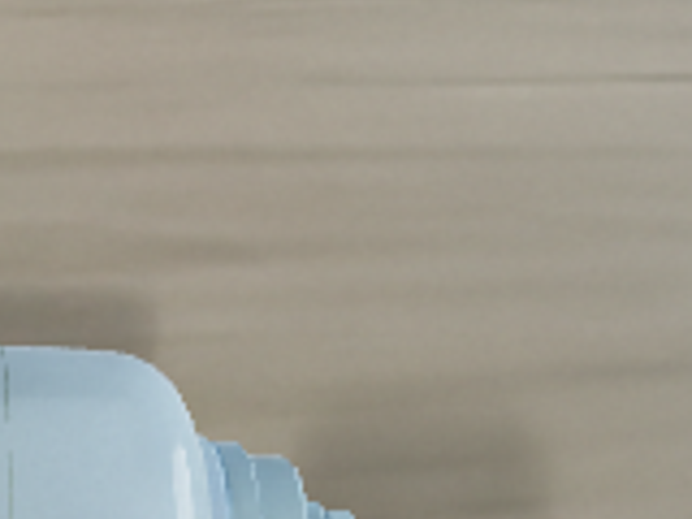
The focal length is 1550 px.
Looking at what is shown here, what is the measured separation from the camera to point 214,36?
444 millimetres

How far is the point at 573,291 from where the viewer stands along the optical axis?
1.418ft

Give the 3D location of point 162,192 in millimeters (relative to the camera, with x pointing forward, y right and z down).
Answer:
(407, -48, -18)

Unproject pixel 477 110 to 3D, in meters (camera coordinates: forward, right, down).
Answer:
(0.460, 0.038, -0.044)

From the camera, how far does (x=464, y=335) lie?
1.353ft

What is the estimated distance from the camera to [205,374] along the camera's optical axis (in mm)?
380

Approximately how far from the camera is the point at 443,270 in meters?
0.42

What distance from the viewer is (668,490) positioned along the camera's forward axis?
1.330ft

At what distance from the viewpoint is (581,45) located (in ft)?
1.61

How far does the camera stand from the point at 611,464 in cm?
40.4

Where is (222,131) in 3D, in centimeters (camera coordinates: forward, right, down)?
(42.5, -3.4, -3.5)

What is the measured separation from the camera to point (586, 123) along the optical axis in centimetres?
47.1
